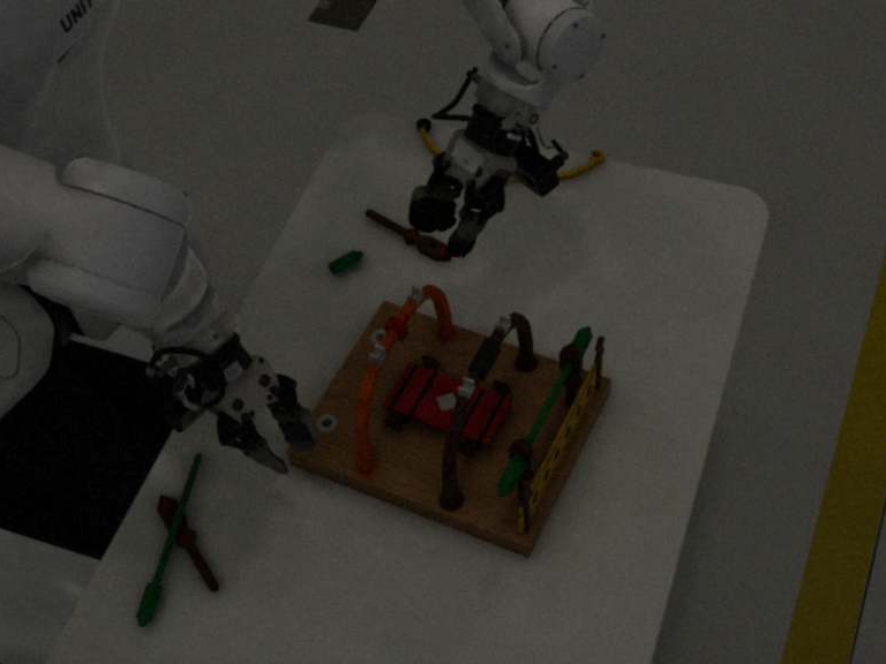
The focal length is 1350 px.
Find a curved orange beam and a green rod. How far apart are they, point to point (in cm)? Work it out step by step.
Curved orange beam: at (365, 445), depth ~ 144.8 cm
Green rod: at (143, 619), depth ~ 140.5 cm
Difference across the image ~ 28.8 cm
Depth difference = 144.8 - 140.5 = 4.3 cm
Total distance = sqrt(difference across the image**2 + depth difference**2) = sqrt(28.8**2 + 4.3**2) = 29.1 cm
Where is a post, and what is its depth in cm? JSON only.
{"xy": [435, 248], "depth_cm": 170.8}
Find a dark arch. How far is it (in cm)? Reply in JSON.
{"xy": [486, 355], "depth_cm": 140.3}
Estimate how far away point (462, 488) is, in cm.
147.3
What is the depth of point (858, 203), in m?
2.654
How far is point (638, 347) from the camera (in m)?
1.619
